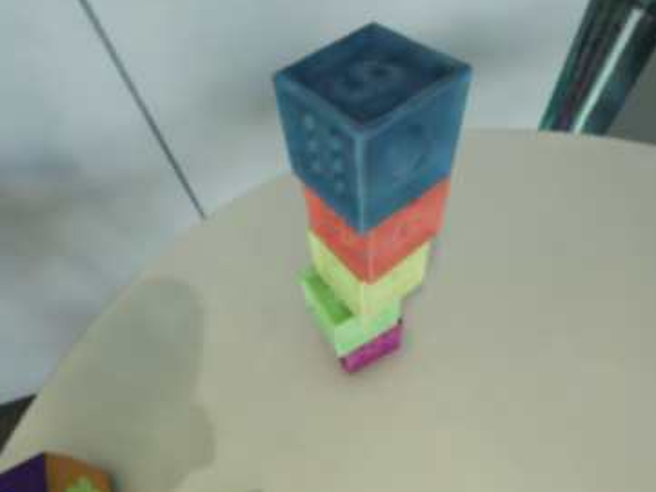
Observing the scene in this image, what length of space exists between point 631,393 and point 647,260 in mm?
137

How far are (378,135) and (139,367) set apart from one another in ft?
1.140

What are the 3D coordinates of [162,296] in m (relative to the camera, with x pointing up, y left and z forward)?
(-0.054, 0.184, 0.412)

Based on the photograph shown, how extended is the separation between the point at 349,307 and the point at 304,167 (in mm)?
114

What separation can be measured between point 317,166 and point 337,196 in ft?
0.053

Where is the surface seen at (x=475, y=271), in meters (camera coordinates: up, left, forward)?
(-0.023, -0.144, 0.397)

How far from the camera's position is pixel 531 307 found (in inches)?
14.56

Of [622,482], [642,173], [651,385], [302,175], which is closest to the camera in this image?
[302,175]

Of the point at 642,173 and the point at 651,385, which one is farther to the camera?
the point at 642,173

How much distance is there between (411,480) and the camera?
0.300 meters

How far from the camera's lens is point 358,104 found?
0.138 meters

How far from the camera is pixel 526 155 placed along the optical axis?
48.2 centimetres

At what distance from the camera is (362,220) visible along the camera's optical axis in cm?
15.6

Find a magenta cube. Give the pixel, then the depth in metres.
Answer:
(367, 354), 0.343 metres

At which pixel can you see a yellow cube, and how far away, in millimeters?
(386, 295), 258 millimeters

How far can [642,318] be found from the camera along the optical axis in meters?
0.356

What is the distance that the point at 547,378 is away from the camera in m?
0.334

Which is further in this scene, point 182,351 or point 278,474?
point 182,351

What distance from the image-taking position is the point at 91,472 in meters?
0.291
